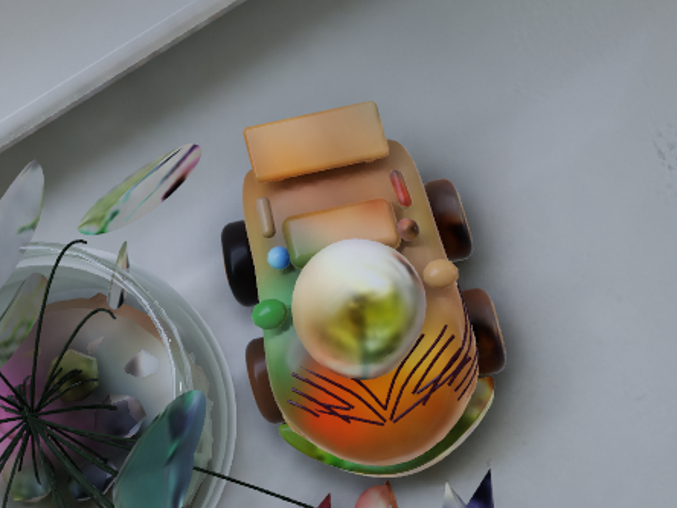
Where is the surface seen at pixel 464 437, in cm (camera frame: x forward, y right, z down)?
(46.5, 4.4, 6.4)

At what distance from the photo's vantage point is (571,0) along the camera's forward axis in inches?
20.30

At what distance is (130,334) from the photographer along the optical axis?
1.544ft

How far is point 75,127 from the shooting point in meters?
0.513

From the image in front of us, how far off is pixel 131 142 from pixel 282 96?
60mm

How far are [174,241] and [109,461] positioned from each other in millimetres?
89

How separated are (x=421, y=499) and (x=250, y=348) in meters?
0.082

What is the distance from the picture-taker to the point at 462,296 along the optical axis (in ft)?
1.473

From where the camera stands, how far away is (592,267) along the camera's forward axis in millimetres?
490

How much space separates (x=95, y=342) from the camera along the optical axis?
469mm

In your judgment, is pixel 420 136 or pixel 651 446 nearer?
pixel 651 446

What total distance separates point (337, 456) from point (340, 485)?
0.091ft

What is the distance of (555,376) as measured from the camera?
481mm

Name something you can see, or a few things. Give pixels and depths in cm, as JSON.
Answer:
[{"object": "orange toy car", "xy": [352, 372], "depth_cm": 42.9}]

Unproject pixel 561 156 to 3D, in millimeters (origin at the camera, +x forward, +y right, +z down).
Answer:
(501, 85, -37)

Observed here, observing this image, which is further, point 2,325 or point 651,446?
point 651,446

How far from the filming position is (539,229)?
1.622 ft

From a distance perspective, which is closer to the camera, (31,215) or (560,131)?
(31,215)
